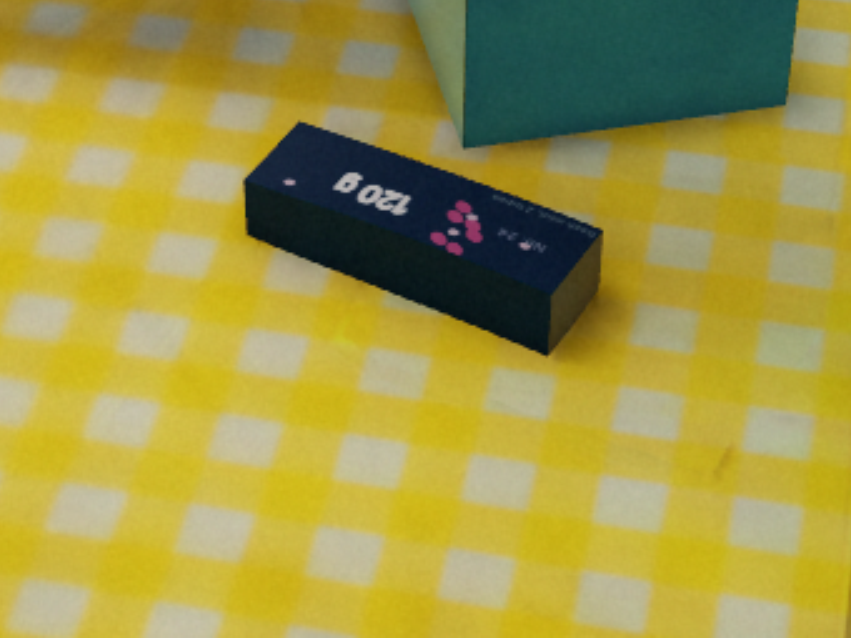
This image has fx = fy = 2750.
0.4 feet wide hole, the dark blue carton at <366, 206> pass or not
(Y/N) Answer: Y
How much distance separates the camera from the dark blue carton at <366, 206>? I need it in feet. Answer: 4.1 feet
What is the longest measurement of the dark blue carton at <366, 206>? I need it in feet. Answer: 0.5 feet
